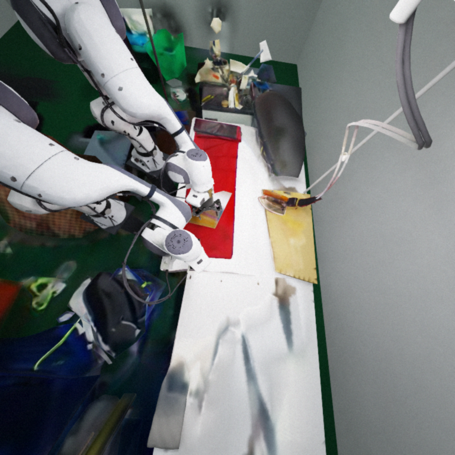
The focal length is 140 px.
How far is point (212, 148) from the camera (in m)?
1.038
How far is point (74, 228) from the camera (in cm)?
116.8
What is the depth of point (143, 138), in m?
0.745
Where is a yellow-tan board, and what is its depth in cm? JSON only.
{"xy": [297, 242], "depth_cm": 86.0}
